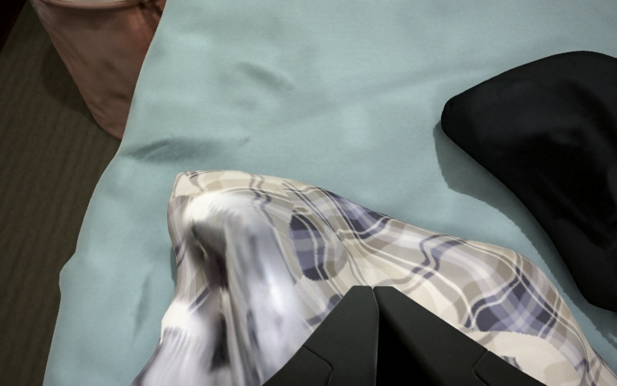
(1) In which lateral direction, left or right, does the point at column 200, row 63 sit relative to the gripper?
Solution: For the point at column 200, row 63, it's left.
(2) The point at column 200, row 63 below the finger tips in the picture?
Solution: No.
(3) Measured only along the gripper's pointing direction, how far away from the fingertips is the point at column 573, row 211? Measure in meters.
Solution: The point at column 573, row 211 is 0.191 meters ahead.
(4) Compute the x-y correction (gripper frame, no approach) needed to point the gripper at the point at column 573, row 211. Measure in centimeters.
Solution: It's 13.7 centimeters to the right and 4.0 centimeters down.
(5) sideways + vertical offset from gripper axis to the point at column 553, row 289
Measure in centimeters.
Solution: The in-plane displacement from the gripper axis to the point at column 553, row 289 amounts to 12.0 centimeters to the right and 7.7 centimeters down.
